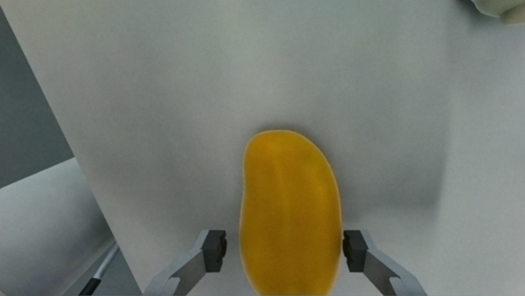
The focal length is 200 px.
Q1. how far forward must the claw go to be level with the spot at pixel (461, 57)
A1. 16 mm

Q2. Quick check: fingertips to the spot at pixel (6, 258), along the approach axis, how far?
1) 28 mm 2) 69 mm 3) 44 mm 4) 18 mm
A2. 2

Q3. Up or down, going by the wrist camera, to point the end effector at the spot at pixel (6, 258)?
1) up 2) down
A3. 2

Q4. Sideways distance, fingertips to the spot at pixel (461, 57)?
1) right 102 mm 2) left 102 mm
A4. 1

